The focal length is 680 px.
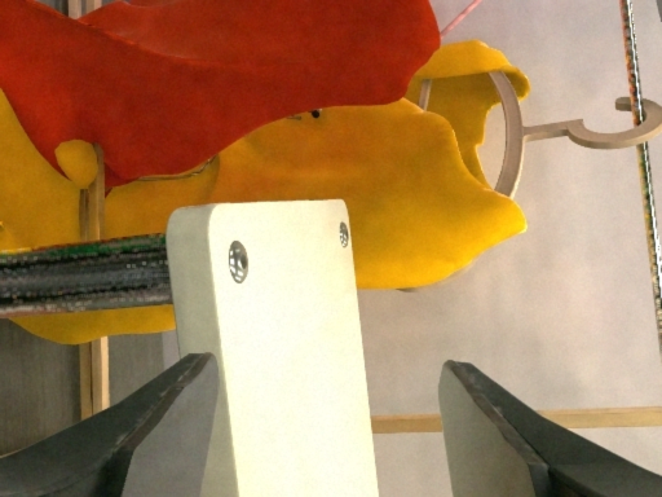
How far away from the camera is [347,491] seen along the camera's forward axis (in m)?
0.345

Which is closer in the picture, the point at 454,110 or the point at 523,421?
the point at 523,421

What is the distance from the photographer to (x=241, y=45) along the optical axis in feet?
1.691

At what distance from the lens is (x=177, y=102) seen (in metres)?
0.535

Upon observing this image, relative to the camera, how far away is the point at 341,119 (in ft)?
2.435

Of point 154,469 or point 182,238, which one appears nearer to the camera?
point 154,469

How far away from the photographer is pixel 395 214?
1.584 ft

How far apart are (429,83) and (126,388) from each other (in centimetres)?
49.7

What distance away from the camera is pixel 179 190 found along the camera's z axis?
82.1cm

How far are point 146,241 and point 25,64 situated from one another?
43.3 cm

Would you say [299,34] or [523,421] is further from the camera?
[299,34]

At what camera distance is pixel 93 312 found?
53.7 cm

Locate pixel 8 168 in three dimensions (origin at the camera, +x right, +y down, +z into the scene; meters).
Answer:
(-0.296, -0.073, 0.628)

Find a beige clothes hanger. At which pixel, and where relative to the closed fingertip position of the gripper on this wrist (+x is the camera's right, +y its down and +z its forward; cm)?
[508,167], offset (15.0, -8.9, 42.7)

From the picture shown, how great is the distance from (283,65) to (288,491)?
0.314 m

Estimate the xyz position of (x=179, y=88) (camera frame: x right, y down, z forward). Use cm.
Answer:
(-11.5, -12.1, 51.6)

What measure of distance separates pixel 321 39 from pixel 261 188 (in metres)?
0.198

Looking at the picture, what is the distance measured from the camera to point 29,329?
1.943 feet
